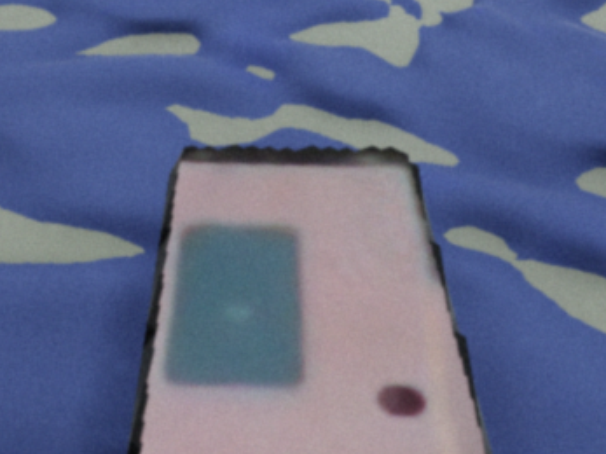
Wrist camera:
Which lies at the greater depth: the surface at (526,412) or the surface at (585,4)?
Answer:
surface at (585,4)
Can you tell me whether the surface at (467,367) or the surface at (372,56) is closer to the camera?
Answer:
surface at (467,367)
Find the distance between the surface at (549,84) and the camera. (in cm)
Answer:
29.6
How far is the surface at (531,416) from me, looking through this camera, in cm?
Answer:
19.6
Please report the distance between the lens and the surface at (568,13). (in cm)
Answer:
35.4
